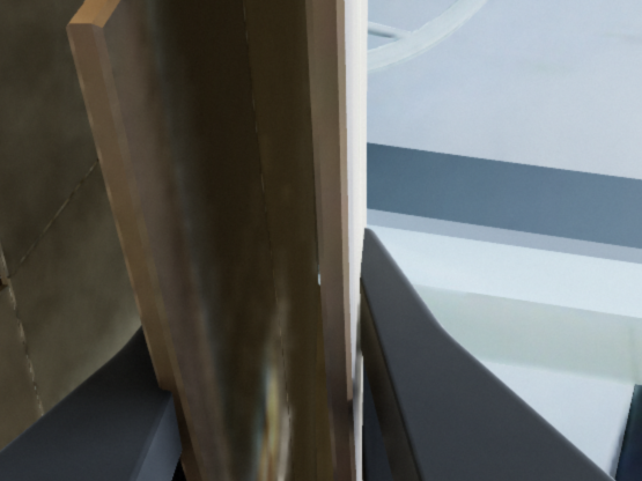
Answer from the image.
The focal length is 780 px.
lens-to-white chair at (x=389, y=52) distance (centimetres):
72.3
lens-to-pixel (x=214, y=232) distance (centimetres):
9.0
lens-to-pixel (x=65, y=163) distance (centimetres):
20.7
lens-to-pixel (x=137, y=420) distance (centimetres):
7.1
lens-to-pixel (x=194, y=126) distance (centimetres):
7.9
